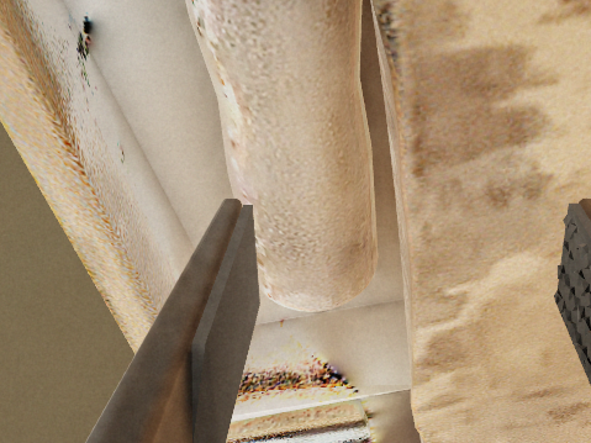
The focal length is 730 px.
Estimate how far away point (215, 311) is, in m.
0.115
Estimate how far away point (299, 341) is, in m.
0.402
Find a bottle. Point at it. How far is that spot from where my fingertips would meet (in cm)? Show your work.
Where the fingertips would meet: pixel (408, 254), depth ≈ 15.7 cm
Bottle: pixel (276, 12), depth ≈ 21.5 cm
Ahead = object depth - fingertip depth = 21.5 - 15.7 = 5.8 cm
Right of the fingertips ≈ -3.6 cm
Down from the fingertips ≈ -6.7 cm
Straight-line distance = √(ahead² + right² + down²) = √(5.8² + (-3.6)² + (-6.7)²) = 9.6 cm
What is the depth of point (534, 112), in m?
0.210
